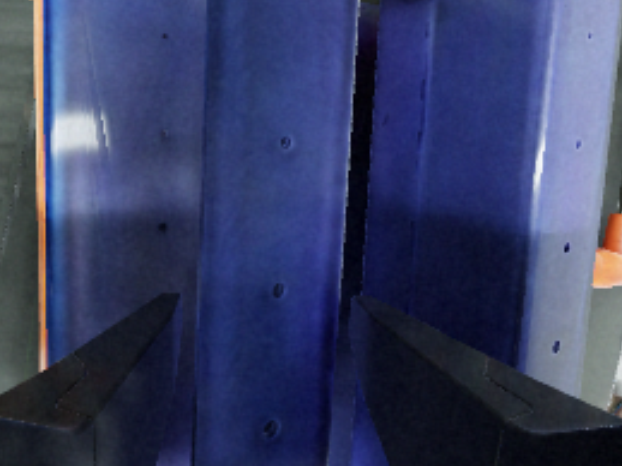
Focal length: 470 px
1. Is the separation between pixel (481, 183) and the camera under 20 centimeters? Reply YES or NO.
YES
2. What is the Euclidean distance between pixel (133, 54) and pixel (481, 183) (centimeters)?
About 8.1 centimeters
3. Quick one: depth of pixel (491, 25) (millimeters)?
About 102 millimeters
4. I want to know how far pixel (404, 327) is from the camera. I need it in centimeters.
About 9.1 centimeters
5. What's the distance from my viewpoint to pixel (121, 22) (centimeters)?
About 9.1 centimeters
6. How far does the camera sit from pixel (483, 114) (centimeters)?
About 10.6 centimeters
